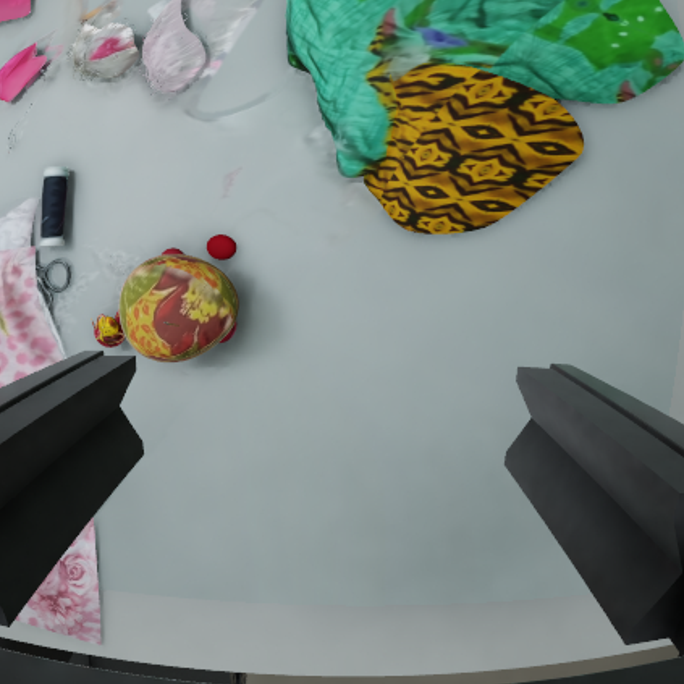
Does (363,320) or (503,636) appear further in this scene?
(503,636)

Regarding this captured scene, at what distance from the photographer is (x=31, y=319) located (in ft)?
1.162

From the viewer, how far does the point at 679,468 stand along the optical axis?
0.166 feet

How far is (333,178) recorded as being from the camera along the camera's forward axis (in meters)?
0.349

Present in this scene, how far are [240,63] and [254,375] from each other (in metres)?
0.228

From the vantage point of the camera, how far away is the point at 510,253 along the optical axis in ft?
1.168

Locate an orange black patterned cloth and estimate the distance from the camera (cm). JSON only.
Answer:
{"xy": [474, 165], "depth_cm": 33.0}

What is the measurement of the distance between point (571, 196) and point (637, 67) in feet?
0.408

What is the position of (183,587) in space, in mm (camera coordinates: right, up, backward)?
(-137, -205, -393)

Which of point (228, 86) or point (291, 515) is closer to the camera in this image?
point (228, 86)

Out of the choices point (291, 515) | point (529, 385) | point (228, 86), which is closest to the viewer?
point (529, 385)

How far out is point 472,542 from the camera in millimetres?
388

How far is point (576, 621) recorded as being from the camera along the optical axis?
0.403 m

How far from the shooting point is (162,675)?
0.780 metres

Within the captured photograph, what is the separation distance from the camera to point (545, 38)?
0.304 metres

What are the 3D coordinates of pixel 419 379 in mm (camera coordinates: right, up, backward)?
(55, -26, -369)

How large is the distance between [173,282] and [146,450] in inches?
5.81

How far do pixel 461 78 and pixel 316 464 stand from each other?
0.291m

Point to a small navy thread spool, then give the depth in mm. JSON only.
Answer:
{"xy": [55, 233], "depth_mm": 335}
